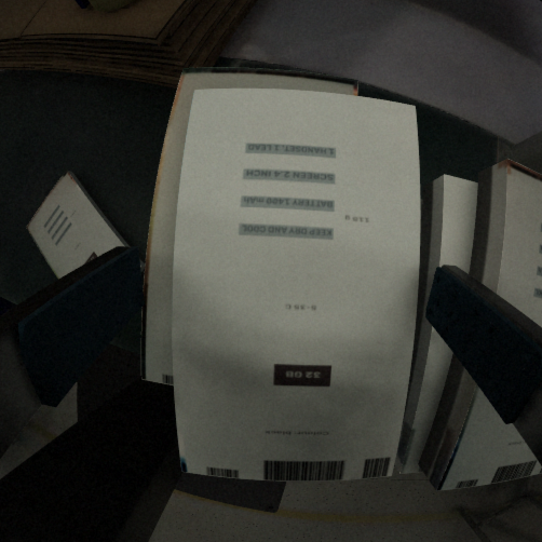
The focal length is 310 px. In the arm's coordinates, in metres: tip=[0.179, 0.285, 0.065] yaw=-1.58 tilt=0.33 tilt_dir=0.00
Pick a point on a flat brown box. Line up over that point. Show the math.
Flat brown box: at (161, 64)
Going straight down, the gripper lands at: (285, 283)
Offset right in the picture ≈ -0.138 m
Offset up in the picture ≈ 0.204 m
Picture right, in the arm's axes = (cos(yaw), sin(yaw)) = (cos(-1.58), sin(-1.58)) = (-0.009, -1.000)
Picture up, in the arm's axes = (-sin(yaw), cos(yaw)) = (1.000, -0.009)
Move = offset right × picture right + offset up × picture up = -0.138 × (-0.009, -1.000) + 0.204 × (1.000, -0.009) = (0.205, 0.136) m
Goal = tip + move = (0.179, 0.285) + (0.205, 0.136) = (0.384, 0.421) m
Length of the move = √(0.205² + 0.136²) = 0.246 m
Lined up before moving (within 0.02 m)? 0.246 ≥ 0.02, so no
